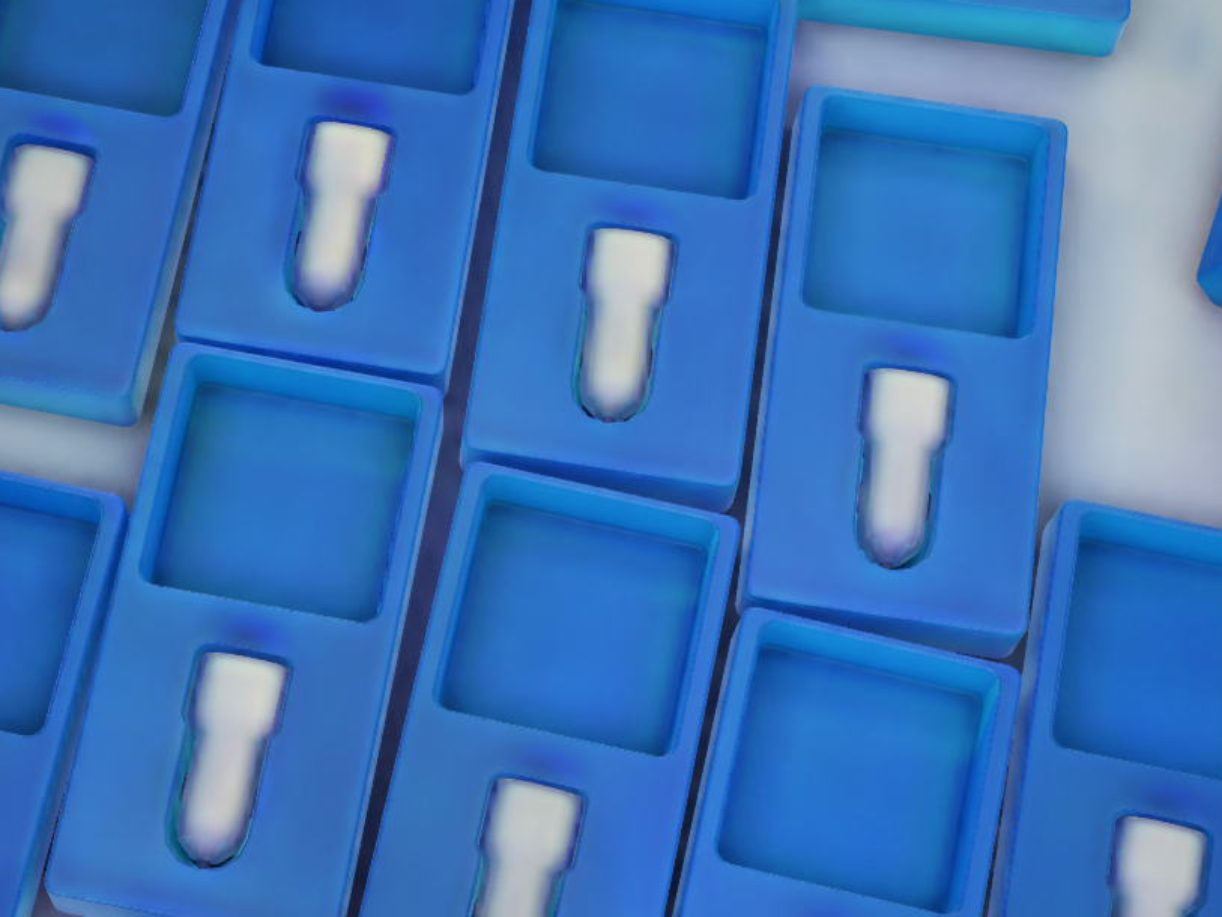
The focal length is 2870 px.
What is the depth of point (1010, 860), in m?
0.776
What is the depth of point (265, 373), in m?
0.824
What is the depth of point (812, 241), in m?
0.860
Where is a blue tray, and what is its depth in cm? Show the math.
Pixel: (532, 614)
Edges: (413, 687), (697, 749)
Apparent size = √((697 − 413)² + (749 − 687)²) = 291 px
Real size ≈ 7.9 cm
Depth = focal length × real size ÷ apparent size = 2870 × 7.9 ÷ 291 = 77.9 cm
